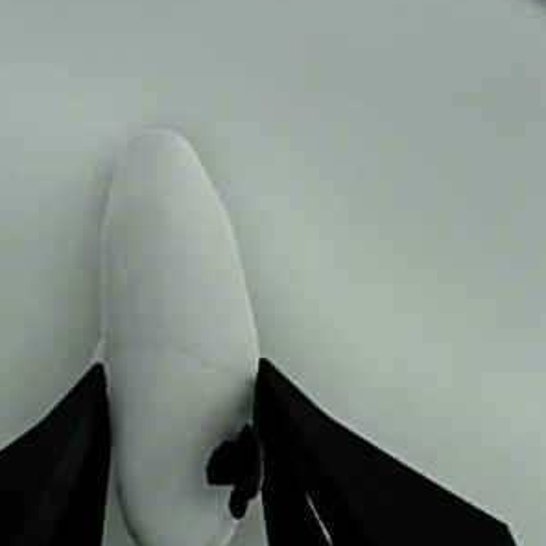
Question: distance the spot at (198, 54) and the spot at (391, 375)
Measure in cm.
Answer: 14.8 cm.

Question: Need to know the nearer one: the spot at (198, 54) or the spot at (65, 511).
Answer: The spot at (65, 511).

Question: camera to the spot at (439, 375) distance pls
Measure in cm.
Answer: 15.6 cm.

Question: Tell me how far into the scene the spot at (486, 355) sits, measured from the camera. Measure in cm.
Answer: 16.2 cm.

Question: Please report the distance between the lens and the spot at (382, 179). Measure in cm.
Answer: 17.0 cm.

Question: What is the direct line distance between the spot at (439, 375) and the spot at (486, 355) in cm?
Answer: 2.5 cm.

